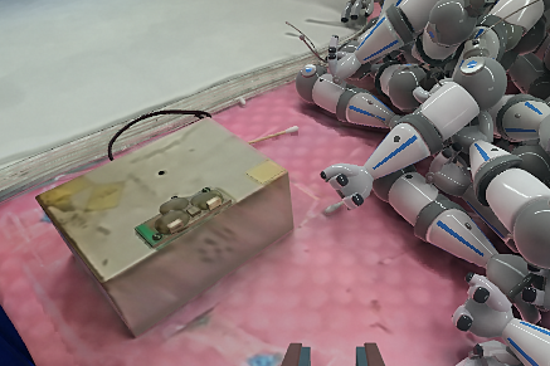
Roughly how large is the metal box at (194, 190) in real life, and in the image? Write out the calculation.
True span ~ 12.4 cm
Edge pixels: (84, 267), (256, 149)
Apparent span = sqrt((256 - 84)**2 + (267 - 149)**2) = 209 px
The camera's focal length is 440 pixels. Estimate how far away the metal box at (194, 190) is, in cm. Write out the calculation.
Depth = focal length * true span / apparent span = 440 * 12.4 / 209 = 26.1 cm
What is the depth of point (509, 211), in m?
0.232
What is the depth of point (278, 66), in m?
0.454
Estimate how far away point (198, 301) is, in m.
0.272
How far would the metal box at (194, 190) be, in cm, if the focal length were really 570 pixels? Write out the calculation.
Depth = focal length * true span / apparent span = 570 * 12.4 / 209 = 33.8 cm
